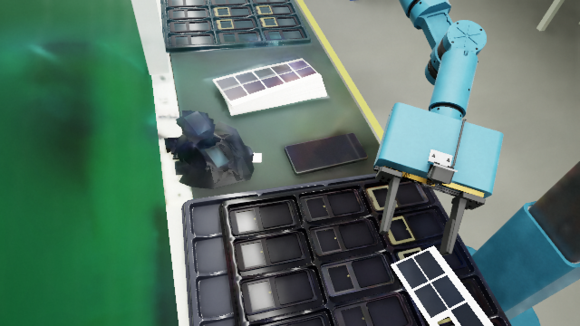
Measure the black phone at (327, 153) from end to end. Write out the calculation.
Real span ≈ 15.6 cm
Opposite edges: (289, 161), (362, 146)
Apparent span = sqrt((362 - 289)^2 + (161 - 146)^2) = 75 px
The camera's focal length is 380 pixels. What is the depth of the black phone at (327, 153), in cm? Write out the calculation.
Distance from the camera = focal length * real span / apparent span = 380 * 15.6 / 75 = 79.0 cm
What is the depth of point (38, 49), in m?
0.888
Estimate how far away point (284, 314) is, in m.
0.518
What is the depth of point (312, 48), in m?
0.985
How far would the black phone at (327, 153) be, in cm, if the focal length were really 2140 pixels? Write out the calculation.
Distance from the camera = focal length * real span / apparent span = 2140 * 15.6 / 75 = 445.1 cm
